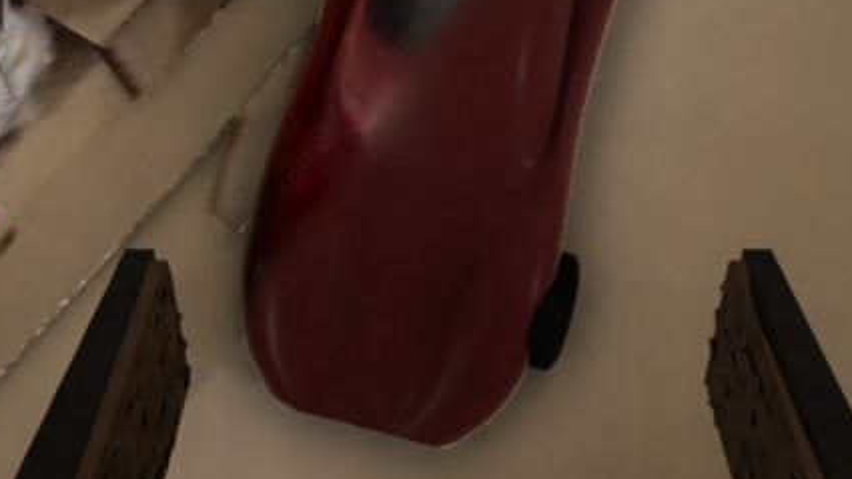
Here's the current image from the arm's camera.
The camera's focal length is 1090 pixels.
The red toy car located at <492, 29>: how far in front of the fingers, along the direction the hand points (inches)? Roughly is fine.
3 inches
Tell me the distance from the viewpoint to the brown offcut located at <161, 43>. I need it in inches. Roughly is fine.
10 inches
Are the gripper and the red toy car located at <492, 29> aligned to within 1 inch? Write 1 for yes and 0 for no.
1
Advance the TCP 3 inches along its approach direction: would it remain short of the spot at pixel <59, 103>? Write 1 for yes and 0 for no.
1
How far do the fingertips need to slide left or right to match up with the spot at pixel <59, 103> (inches)? Roughly is fine.
left 4 inches
